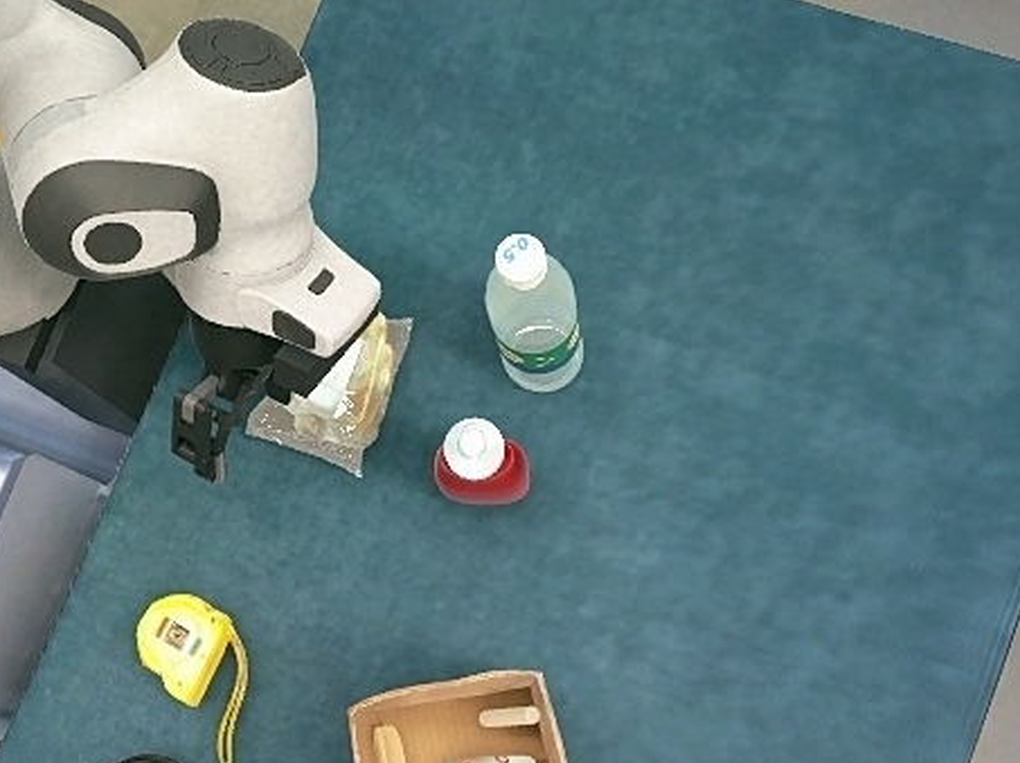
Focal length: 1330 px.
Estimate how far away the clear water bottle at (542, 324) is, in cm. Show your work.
True size ≈ 6.2 cm
Endpoints: (495, 335), (578, 316)
Size in pixels = √((578 - 495)² + (335 - 316)²) = 85 px
Distance = focal length · true size / size in pixels = 1330 · 6.2 / 85 = 97.0 cm
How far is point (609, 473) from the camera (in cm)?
106.8
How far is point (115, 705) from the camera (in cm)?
109.4
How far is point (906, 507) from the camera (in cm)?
103.3
